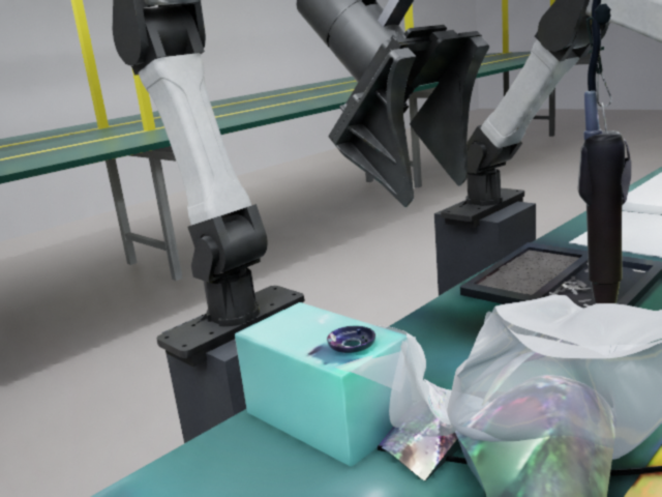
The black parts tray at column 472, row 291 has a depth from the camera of 34 inches.
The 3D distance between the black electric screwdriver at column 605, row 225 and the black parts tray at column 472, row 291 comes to 11 inches.
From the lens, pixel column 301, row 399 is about 23 inches away.
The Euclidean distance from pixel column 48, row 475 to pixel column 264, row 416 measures 58 inches.
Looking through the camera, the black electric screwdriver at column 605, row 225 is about 23 inches away.
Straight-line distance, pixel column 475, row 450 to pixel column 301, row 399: 6 inches.
